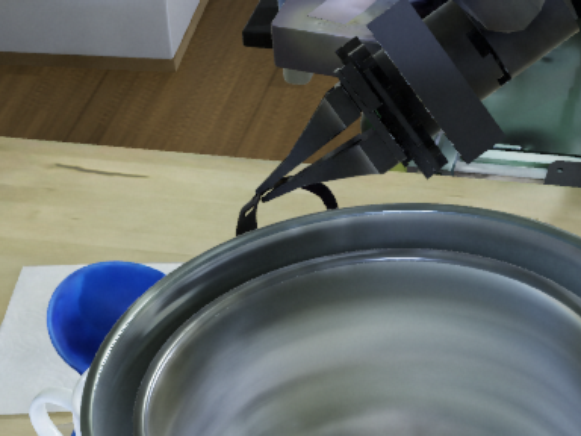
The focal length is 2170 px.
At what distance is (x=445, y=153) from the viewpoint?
1.822m

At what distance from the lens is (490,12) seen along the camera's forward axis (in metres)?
1.148

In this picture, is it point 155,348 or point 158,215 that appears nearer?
point 155,348

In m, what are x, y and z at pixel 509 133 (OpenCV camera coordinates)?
(0.186, -0.071, 1.840)

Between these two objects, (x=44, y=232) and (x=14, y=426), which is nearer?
(x=14, y=426)

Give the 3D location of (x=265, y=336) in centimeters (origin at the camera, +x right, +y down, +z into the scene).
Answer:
(-1.2, 5.5, 100.3)

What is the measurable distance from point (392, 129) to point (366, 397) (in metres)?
0.204

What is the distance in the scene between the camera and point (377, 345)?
1.024 meters

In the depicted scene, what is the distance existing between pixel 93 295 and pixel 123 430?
37.8 centimetres

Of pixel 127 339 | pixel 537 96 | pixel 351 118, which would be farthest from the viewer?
pixel 537 96

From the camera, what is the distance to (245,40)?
2.054 metres

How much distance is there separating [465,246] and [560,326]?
62 millimetres

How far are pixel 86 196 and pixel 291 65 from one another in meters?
0.355

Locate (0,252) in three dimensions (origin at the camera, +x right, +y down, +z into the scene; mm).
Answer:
(-223, 26, 1676)

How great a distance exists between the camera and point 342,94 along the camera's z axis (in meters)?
1.177

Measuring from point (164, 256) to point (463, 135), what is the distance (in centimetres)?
56.4

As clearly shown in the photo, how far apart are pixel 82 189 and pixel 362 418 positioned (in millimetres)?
743

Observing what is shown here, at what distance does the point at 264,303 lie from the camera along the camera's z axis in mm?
996

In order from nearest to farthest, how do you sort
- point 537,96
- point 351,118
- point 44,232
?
point 351,118, point 44,232, point 537,96

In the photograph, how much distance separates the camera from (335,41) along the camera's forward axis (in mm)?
1983

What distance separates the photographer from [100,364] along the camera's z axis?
3.038ft

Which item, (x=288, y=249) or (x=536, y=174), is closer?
(x=288, y=249)

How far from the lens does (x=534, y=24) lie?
3.918ft
